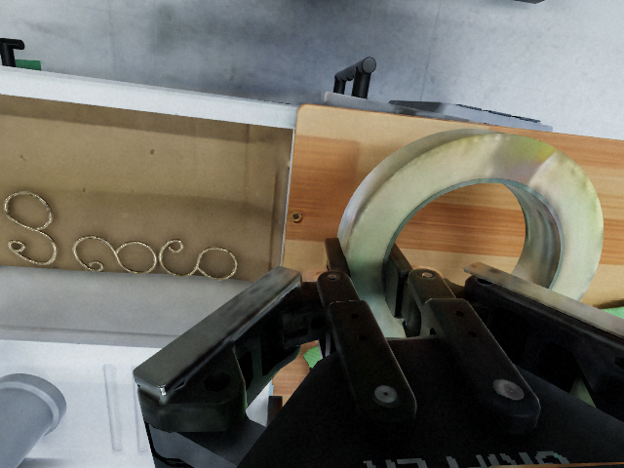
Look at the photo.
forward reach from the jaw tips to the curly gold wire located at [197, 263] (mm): 137
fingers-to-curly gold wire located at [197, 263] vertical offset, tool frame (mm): 71 down
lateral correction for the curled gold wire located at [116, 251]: left
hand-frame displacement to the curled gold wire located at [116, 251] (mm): 185 left; 55 down; 134 forward
